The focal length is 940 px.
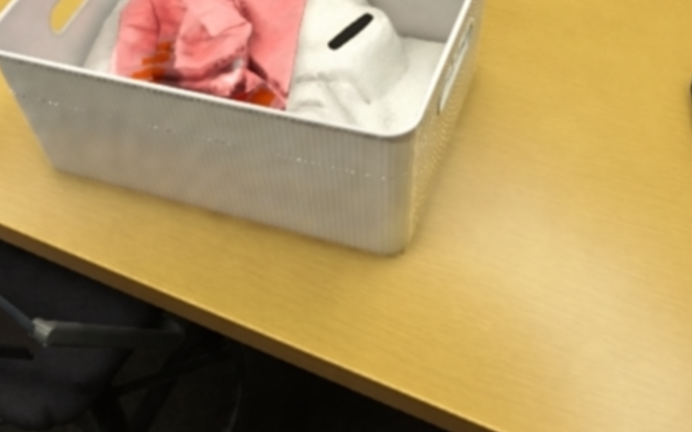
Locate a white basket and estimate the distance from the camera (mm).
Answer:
(322, 176), 740 mm

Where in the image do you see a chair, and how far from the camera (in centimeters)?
(14,329), 83.5 centimeters

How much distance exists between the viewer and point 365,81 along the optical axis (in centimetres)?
86.9

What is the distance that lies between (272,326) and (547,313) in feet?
0.718

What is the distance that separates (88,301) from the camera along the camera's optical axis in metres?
1.100

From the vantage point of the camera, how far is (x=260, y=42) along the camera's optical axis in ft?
2.827

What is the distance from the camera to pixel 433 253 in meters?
0.807

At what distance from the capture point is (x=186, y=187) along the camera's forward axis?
823 mm

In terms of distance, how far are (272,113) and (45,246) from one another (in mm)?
283

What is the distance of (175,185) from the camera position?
82.7 centimetres

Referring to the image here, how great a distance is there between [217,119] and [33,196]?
247 mm

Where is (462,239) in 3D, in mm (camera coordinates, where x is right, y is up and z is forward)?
(98, -19, 815)

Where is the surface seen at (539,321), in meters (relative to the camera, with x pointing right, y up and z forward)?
(0.151, -0.082, 0.762)

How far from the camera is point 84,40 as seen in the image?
0.902 m

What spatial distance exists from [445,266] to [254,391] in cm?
114.0

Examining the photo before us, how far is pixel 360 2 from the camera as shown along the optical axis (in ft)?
3.007
